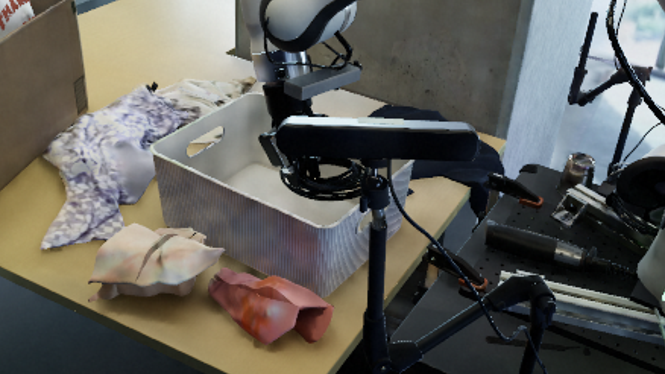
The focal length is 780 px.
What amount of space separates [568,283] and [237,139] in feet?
2.324

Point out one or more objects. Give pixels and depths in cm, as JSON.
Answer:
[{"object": "pinkish red cloth", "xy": [255, 316], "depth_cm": 118.2}, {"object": "cream clothing", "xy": [170, 250], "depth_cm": 120.0}, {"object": "purple patterned clothing", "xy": [96, 151], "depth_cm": 154.1}]

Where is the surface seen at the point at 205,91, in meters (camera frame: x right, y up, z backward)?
(-0.287, 0.216, -1.802)

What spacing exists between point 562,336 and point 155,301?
63.6cm

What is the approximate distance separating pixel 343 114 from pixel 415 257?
540 mm

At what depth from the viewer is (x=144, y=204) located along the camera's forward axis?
4.888ft

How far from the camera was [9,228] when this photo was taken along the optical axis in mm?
1408

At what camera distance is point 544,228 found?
1.298 metres

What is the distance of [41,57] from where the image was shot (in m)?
1.554

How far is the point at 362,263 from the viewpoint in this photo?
1354mm

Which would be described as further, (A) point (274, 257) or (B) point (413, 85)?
(B) point (413, 85)

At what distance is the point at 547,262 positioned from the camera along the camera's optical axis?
47.06 inches

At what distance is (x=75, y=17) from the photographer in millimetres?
1649

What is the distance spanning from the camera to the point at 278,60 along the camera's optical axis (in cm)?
121.9

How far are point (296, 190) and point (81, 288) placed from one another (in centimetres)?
37.9

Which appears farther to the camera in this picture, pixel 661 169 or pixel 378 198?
pixel 661 169

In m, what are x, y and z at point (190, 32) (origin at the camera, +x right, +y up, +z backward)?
(-0.387, 0.422, -2.173)

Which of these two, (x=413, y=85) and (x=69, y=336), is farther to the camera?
(x=69, y=336)
